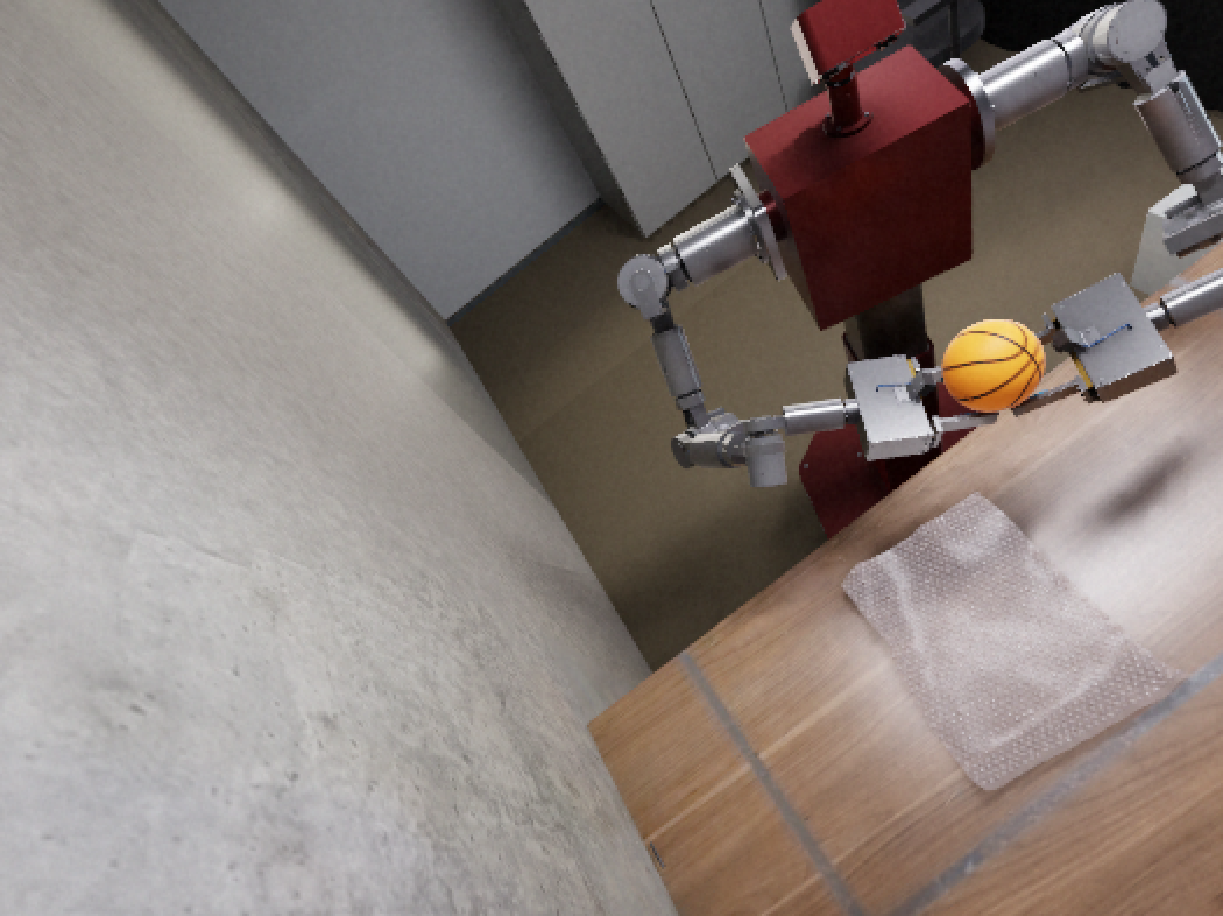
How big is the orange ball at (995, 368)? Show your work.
Real span ≈ 11.7 cm
Edges: (959, 332), (1025, 398)
Apparent span = √((1025 - 959)² + (398 - 332)²) = 93 px
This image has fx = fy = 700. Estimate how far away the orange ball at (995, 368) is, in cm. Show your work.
Distance from the camera = focal length × real span / apparent span = 700 × 11.7 / 93 = 88.1 cm
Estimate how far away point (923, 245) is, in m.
1.091
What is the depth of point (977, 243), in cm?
242.2
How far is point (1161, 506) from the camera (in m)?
1.042
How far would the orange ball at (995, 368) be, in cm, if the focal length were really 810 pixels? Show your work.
Distance from the camera = focal length × real span / apparent span = 810 × 11.7 / 93 = 101.9 cm
